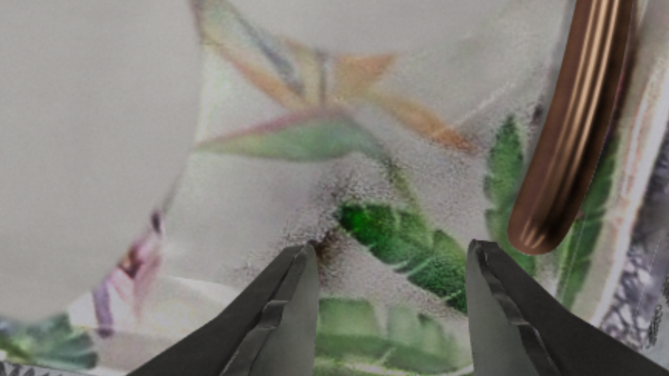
Input: Is point (453, 285) farther from the camera than point (481, 271), or is it the other way around?
(A) point (453, 285)
(B) point (481, 271)
Output: A
Input: How far back from the lens is point (580, 219)?
(A) 22.6 centimetres
(B) 34.6 centimetres
(C) 14.8 centimetres
Output: A
Input: If you measured straight from point (59, 293) to point (453, 285) with a ruler, what would you get?
(A) 3.4 centimetres
(B) 11.0 centimetres
(C) 6.1 centimetres
(D) 19.6 centimetres
Output: B
